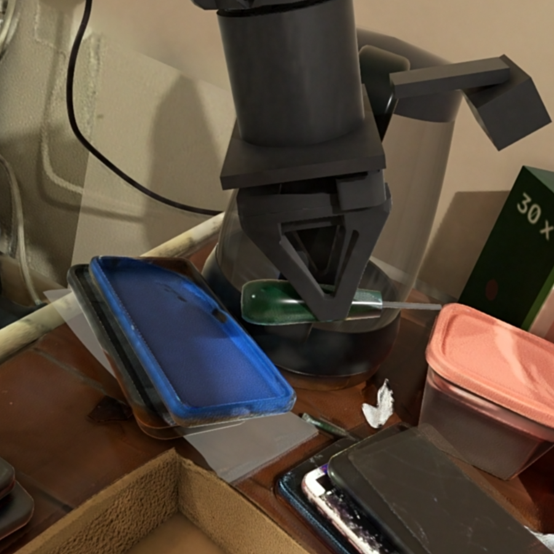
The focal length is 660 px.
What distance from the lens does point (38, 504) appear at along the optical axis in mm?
333

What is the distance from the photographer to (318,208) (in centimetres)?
28.7

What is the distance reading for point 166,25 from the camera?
2.301ft

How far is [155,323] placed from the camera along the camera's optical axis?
0.430 m

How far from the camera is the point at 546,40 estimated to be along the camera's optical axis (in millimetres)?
551

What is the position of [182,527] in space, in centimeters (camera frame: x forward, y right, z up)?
(34.1, -4.8, -12.7)

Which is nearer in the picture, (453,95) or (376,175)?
(376,175)

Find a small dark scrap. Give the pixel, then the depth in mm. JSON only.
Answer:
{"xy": [116, 411], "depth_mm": 399}

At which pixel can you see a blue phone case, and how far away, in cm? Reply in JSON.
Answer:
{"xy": [193, 345], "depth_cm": 42.2}

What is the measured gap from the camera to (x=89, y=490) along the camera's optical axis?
349 millimetres

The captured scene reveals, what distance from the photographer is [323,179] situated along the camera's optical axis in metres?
0.299

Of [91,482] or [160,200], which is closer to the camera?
[91,482]

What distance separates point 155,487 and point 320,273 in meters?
0.137

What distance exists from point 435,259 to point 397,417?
0.231 meters

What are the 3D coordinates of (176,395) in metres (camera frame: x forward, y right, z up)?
(0.357, -0.054, -0.063)

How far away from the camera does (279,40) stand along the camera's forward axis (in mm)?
255

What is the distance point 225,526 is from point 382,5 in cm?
47.2

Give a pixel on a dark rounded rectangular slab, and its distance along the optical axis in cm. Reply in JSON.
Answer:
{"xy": [466, 534], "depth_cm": 35.8}

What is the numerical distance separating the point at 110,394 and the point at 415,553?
0.200 meters

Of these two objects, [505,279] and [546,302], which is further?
[505,279]
